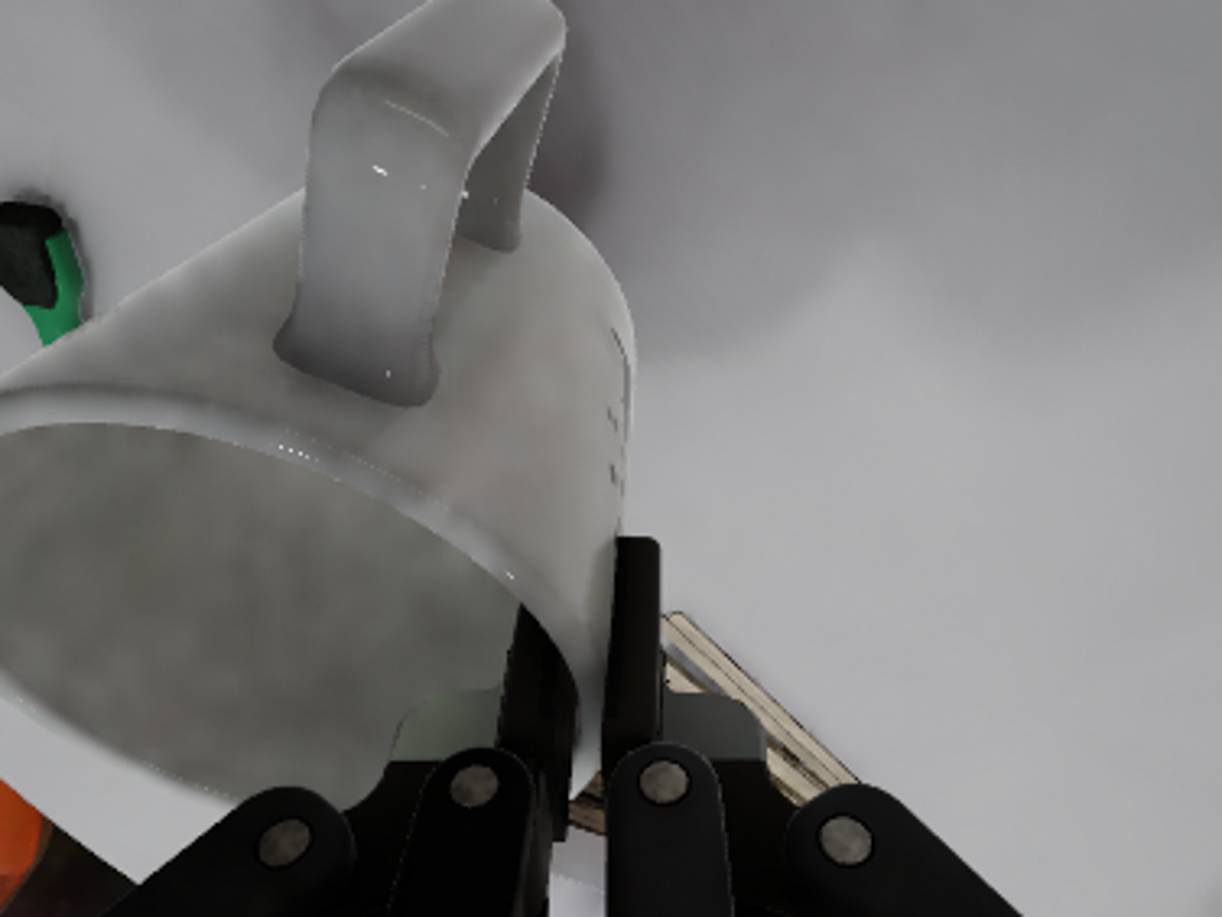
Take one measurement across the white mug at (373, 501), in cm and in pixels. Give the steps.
Real span ≈ 11.5 cm
Endpoints: (85, 754), (619, 286)
Apparent span = √((619 - 85)² + (754 - 286)²) = 710 px
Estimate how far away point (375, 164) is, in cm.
7.6
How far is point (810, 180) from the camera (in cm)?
19.9
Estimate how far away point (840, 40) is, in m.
0.180
